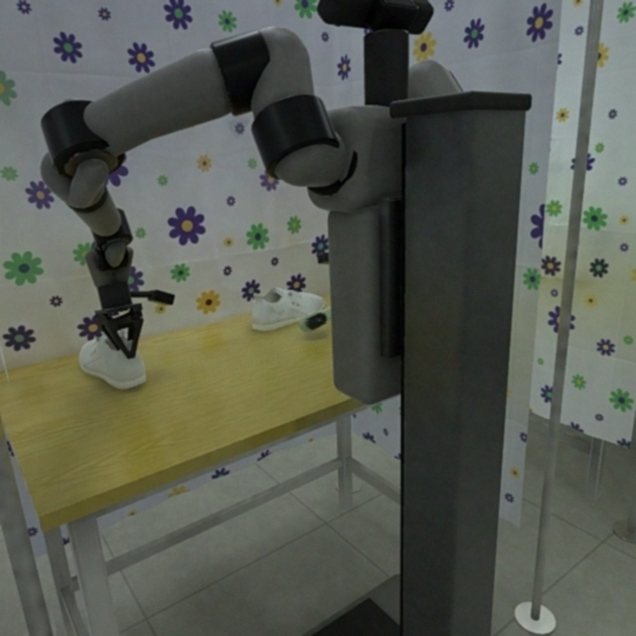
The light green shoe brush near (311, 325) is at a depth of one hundred twenty-six centimetres.
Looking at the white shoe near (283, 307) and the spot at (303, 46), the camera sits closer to the spot at (303, 46).
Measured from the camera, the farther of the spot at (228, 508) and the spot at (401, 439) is the spot at (228, 508).
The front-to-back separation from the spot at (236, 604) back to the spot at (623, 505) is thirty-three centimetres.
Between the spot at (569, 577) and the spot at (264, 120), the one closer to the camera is the spot at (264, 120).
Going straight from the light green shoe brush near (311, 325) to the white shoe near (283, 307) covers fifteen centimetres.
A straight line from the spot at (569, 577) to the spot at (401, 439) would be one hundred seven centimetres long.
